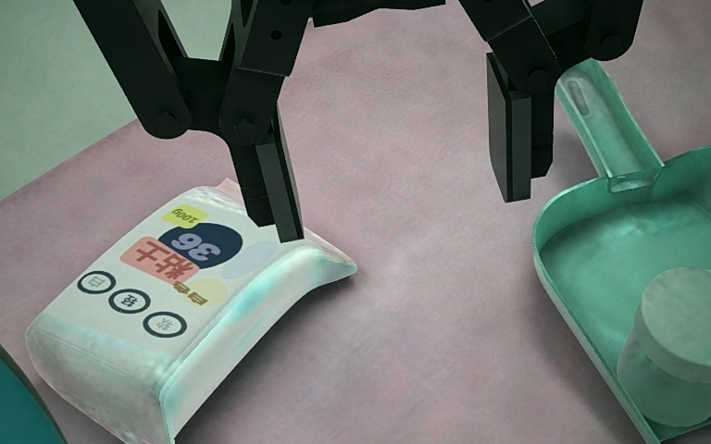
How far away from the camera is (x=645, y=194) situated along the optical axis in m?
0.54

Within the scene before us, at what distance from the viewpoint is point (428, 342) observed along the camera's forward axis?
19.15 inches

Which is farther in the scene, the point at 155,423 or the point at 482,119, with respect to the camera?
the point at 482,119

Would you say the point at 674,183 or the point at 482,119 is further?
the point at 482,119

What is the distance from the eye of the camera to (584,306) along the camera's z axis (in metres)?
0.50

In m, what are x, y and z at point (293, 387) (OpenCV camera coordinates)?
(-0.027, 0.072, 0.470)

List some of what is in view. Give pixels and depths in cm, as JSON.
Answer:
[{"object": "white pack", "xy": [150, 283], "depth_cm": 44.7}]

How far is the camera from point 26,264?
1.669 feet

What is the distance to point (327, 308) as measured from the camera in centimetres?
49.5

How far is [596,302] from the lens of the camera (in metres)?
0.50

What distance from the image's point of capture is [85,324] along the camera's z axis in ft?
1.42

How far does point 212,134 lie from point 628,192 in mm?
214

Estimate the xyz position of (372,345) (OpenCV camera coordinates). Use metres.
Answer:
(0.008, 0.056, 0.484)

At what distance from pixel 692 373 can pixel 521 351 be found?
0.279ft

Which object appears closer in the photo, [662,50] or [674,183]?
[674,183]

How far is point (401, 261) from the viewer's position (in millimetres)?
516

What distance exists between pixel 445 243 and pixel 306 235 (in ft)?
0.23

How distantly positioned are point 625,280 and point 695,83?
0.16m
